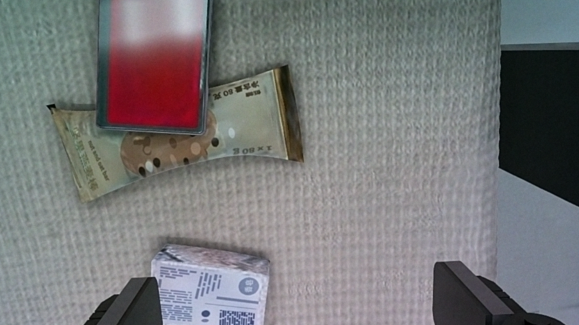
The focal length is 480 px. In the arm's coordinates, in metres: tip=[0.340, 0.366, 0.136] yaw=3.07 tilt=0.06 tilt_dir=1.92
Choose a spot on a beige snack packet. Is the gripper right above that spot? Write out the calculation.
Beige snack packet: pixel (241, 115)
Going straight down, the gripper lands at: (275, 150)
Gap right in the image ≈ -0.024 m
Gap up in the image ≈ 0.030 m
Image right, in the arm's axes = (cos(yaw), sin(yaw)) = (cos(3.07), sin(3.07)) = (-0.997, 0.072)
Image up, in the arm's axes = (-sin(yaw), cos(yaw)) = (-0.072, -0.997)
Move = gap right × image right + gap up × image up = -0.024 × (-0.997, 0.072) + 0.030 × (-0.072, -0.997) = (0.022, -0.032) m
Goal = tip + move = (0.340, 0.366) + (0.022, -0.032) = (0.362, 0.334) m
Distance to move = √(0.022² + (-0.032)²) = 0.039 m
Lined up (within 0.02 m)? 0.039 ≥ 0.02, so no
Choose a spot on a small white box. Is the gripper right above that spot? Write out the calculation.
Small white box: pixel (177, 270)
Going straight down, the gripper lands at: (275, 150)
Gap right in the image ≈ -0.085 m
Gap up in the image ≈ -0.090 m
Image right, in the arm's axes = (cos(yaw), sin(yaw)) = (cos(3.07), sin(3.07)) = (-0.997, 0.072)
Image up, in the arm's axes = (-sin(yaw), cos(yaw)) = (-0.072, -0.997)
Move = gap right × image right + gap up × image up = -0.085 × (-0.997, 0.072) + (-0.090) × (-0.072, -0.997) = (0.091, 0.084) m
Goal = tip + move = (0.340, 0.366) + (0.091, 0.084) = (0.431, 0.450) m
Distance to move = √(0.091² + 0.084²) = 0.124 m
Lined up (within 0.02 m)? 0.124 ≥ 0.02, so no
